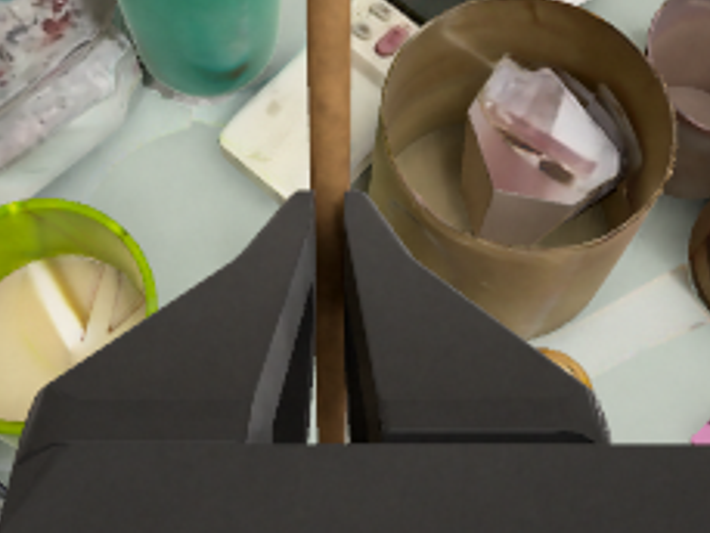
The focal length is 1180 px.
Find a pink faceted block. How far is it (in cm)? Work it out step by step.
Location: (516, 175)
Endpoints: (465, 146), (629, 167)
Apparent size = sqrt((629 - 465)^2 + (167 - 146)^2) = 165 px
Actual size: about 6.9 cm
Distance from the camera = focal length * actual size / apparent size = 1180 * 6.9 / 165 = 49.3 cm
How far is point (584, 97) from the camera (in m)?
0.505
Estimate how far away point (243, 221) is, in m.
0.535
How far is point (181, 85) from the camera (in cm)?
53.4
